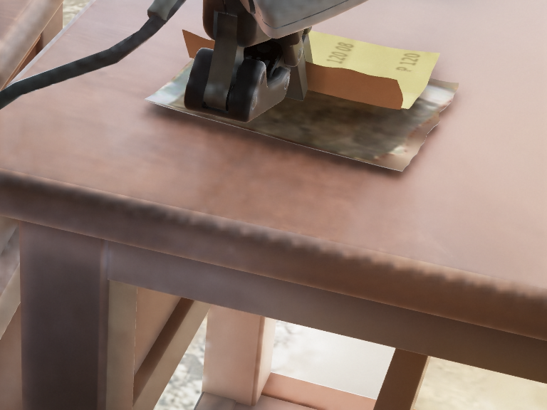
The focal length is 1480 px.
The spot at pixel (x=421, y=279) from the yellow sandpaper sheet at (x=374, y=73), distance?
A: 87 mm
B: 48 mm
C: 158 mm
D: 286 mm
C
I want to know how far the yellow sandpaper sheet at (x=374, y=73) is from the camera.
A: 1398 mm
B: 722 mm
B
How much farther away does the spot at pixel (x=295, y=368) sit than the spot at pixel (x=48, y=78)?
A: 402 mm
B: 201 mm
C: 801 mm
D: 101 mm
C
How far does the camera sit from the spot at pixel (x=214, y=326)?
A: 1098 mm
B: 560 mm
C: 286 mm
A
